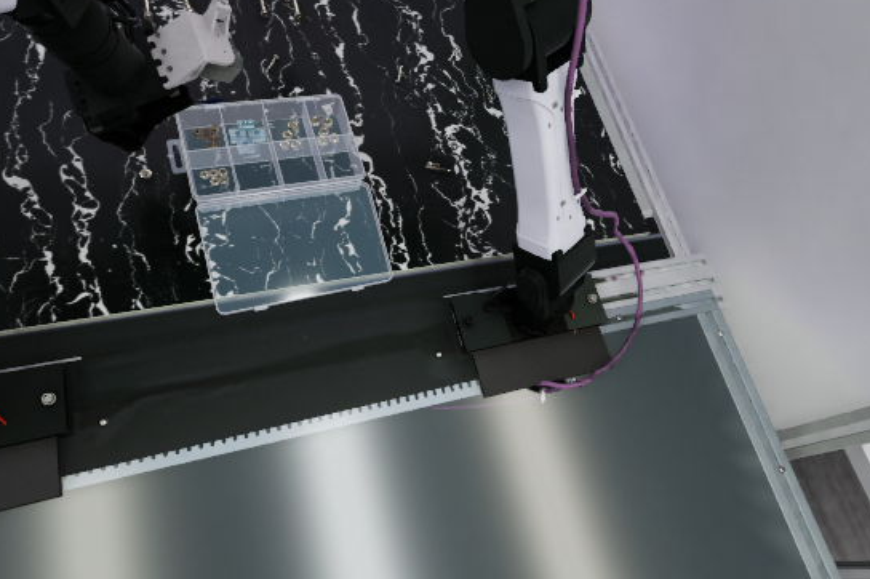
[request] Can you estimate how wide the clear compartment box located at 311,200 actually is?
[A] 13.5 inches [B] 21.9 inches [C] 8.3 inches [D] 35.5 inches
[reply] [C]
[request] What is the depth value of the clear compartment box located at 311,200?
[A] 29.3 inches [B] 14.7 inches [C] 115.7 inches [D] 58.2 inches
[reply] [A]
